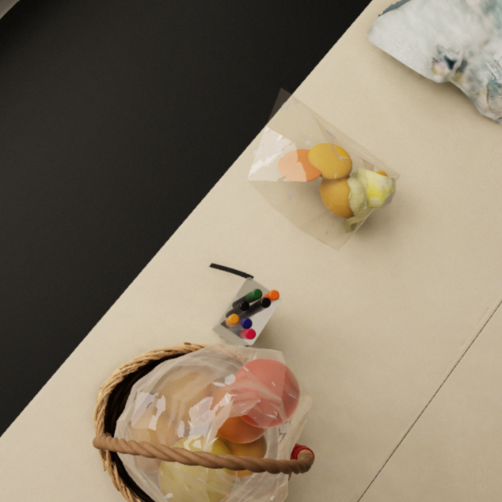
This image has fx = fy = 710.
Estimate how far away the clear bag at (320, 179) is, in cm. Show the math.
Real size: about 17.1 cm
Edge pixels: (262, 136), (368, 215)
Size in pixels = sqrt((368 - 262)^2 + (215 - 136)^2) = 132 px
Distance from the camera = focal length * real size / size in pixels = 710 * 17.1 / 132 = 92.0 cm
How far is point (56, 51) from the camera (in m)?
1.739
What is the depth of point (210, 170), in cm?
177.1
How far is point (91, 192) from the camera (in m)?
1.716
